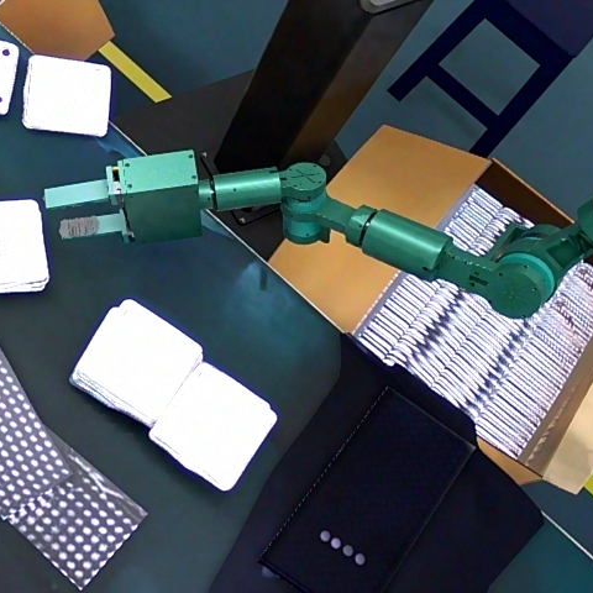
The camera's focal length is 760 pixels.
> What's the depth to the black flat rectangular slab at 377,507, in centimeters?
100.5
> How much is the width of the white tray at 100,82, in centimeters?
12.0
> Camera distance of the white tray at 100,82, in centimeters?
111.5
